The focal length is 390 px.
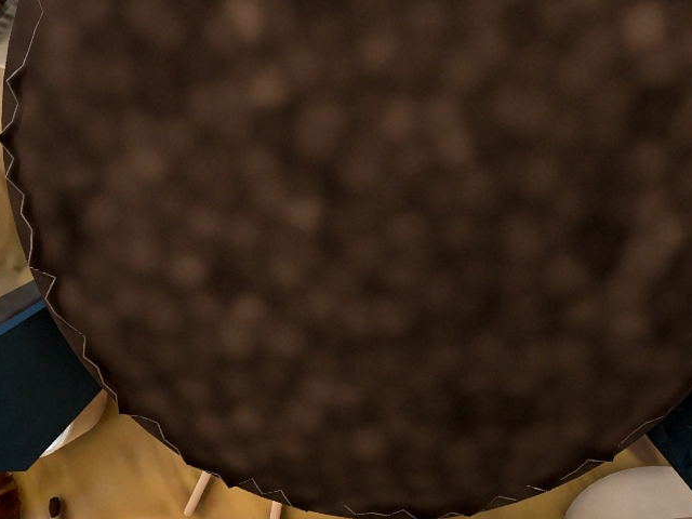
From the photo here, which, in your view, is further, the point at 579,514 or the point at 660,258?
the point at 579,514

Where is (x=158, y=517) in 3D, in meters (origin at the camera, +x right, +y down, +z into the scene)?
(-0.131, 0.180, 0.269)

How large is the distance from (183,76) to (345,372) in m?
0.04

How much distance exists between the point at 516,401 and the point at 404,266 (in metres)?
0.02

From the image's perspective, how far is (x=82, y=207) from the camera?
0.04m

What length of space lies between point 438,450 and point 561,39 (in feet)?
0.16

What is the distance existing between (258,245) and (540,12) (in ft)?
0.12

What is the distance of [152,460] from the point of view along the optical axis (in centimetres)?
26.5

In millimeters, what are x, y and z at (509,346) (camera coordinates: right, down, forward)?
(19, 10, 45)

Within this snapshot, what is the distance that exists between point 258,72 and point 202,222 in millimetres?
17

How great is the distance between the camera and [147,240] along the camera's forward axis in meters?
0.04

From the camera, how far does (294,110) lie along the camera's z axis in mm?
41

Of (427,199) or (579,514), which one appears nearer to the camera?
(427,199)

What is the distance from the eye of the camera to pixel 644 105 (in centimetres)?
4.0

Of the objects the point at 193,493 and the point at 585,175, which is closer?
the point at 585,175

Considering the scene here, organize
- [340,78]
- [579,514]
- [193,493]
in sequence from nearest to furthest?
[340,78] → [579,514] → [193,493]

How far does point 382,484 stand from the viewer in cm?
5.0

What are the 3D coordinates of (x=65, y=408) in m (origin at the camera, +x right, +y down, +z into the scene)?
(-0.044, 0.023, 0.060)

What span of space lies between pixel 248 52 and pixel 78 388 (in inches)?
2.29

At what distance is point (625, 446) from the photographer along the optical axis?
0.164 feet

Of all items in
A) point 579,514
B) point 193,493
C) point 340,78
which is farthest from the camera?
point 193,493

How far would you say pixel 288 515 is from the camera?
24.5 centimetres

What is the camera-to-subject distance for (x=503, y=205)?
1.66 inches
